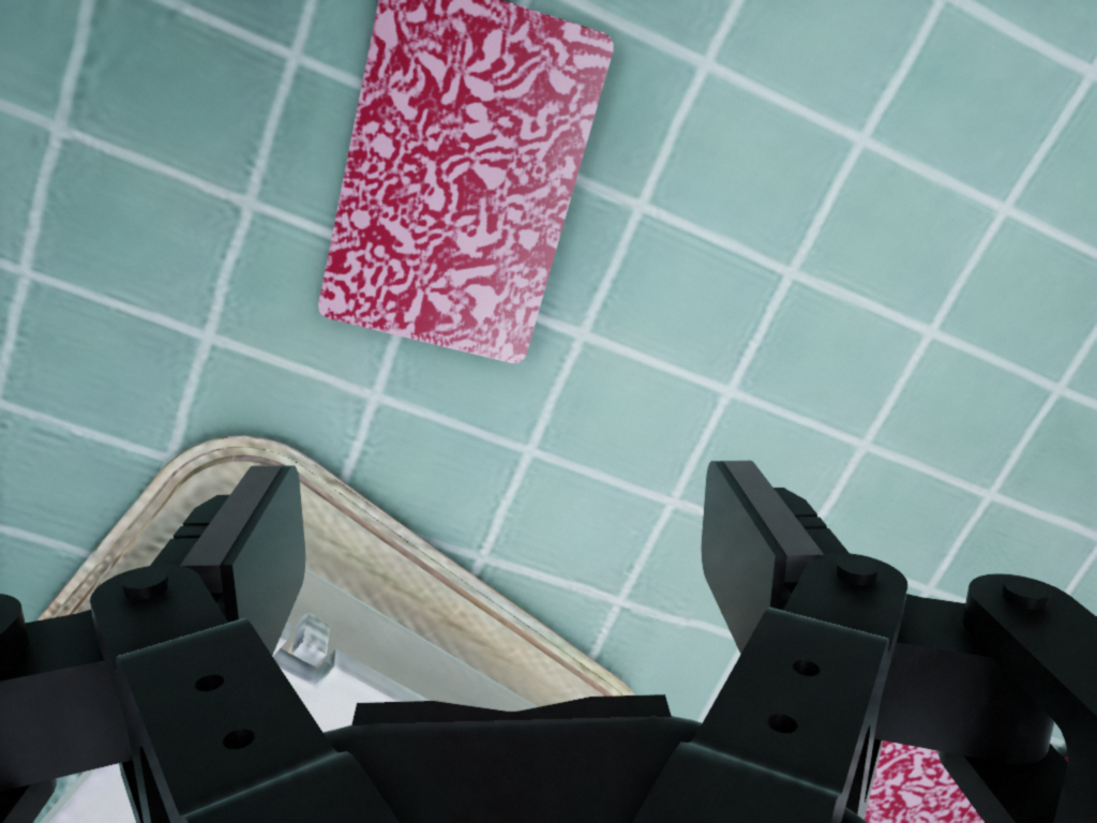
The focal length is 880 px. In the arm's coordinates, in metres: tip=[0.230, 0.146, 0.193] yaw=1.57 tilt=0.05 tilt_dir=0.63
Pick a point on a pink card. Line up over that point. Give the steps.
Pink card: pixel (414, 198)
Going straight down, the gripper lands at: (491, 351)
Error right in the picture ≈ -0.019 m
Error up in the picture ≈ 0.041 m
Picture right, in the arm's axes = (cos(yaw), sin(yaw)) = (cos(1.57), sin(1.57)) = (0.001, 1.000)
Picture up, in the arm's axes = (-sin(yaw), cos(yaw)) = (-1.000, 0.001)
Move = error right × picture right + error up × picture up = -0.019 × (0.001, 1.000) + 0.041 × (-1.000, 0.001) = (-0.041, -0.019) m
New position = tip + move = (0.230, 0.146) + (-0.041, -0.019) = (0.189, 0.127) m
Distance to move = √((-0.041)² + (-0.019)²) = 0.045 m
Lined up before the move (within 0.02 m)? 0.045 ≥ 0.02, so no
